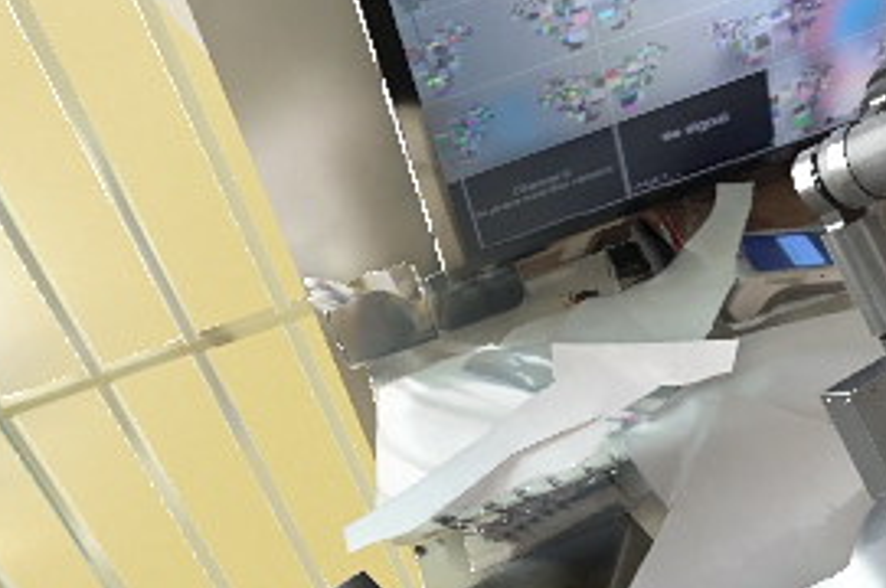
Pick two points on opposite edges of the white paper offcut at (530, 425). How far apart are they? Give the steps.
True size ≈ 33.9 cm
Opposite edges: (344, 538), (666, 343)
Size in the image = √((666 − 344)² + (538 − 343)²) = 376 px
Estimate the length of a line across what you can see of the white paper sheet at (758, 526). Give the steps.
True size ≈ 14.0 cm
Opposite edges: (677, 488), (846, 568)
Size in the image = √((846 − 677)² + (568 − 488)²) = 187 px
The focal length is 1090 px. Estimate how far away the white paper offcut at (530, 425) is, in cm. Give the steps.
Distance from the camera = focal length × true size / size in the image = 1090 × 33.9 / 376 = 98.3 cm
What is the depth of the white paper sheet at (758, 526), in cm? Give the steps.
Distance from the camera = focal length × true size / size in the image = 1090 × 14.0 / 187 = 81.6 cm
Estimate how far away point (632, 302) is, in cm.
111.5
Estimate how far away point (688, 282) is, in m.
1.083
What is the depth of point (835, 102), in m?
1.206
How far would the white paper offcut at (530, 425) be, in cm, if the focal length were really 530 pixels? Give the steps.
Distance from the camera = focal length × true size / size in the image = 530 × 33.9 / 376 = 47.8 cm
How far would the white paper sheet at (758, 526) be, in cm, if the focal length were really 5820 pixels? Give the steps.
Distance from the camera = focal length × true size / size in the image = 5820 × 14.0 / 187 = 435.7 cm
